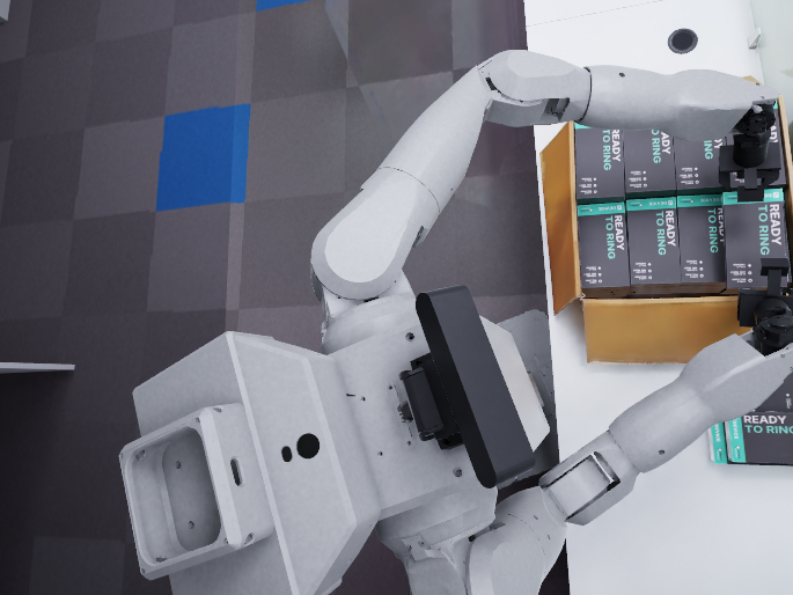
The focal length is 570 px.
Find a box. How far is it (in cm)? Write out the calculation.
Position in the image: (599, 250)
Endpoints: (601, 203), (605, 289)
Size in the image = √((605 - 601)² + (289 - 203)²) = 86 px
Actual size ≈ 20.0 cm
Distance = focal length × actual size / size in the image = 570 × 20.0 / 86 = 132.6 cm
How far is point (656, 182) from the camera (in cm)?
126.6
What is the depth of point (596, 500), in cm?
97.3
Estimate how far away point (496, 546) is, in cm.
66.6
